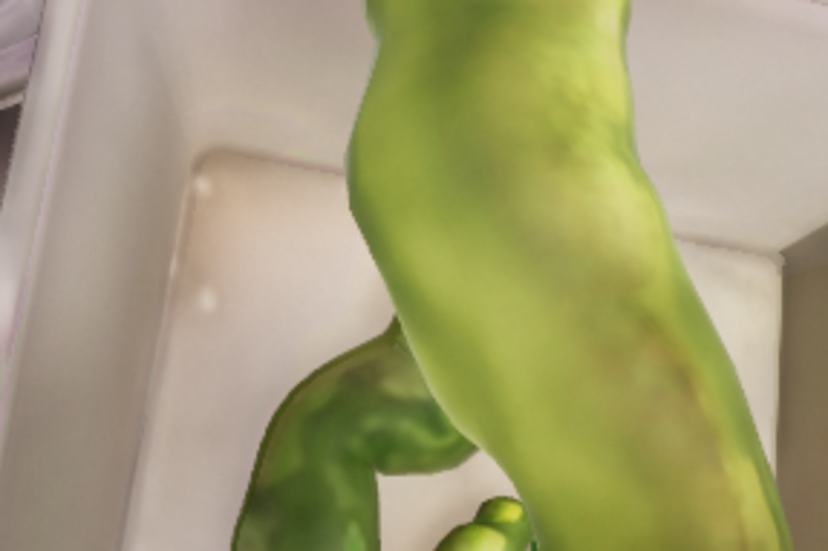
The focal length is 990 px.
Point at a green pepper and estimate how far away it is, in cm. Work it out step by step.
Pixel: (483, 212)
Edges: (452, 421), (724, 346)
Size in pixels = sqrt((724 - 452)^2 + (421 - 346)^2) = 282 px
Physical size: about 2.9 cm
Distance from the camera = focal length * physical size / size in pixels = 990 * 2.9 / 282 = 10.2 cm
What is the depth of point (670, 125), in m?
0.283
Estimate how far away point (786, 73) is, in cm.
25.4
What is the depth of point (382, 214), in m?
0.099
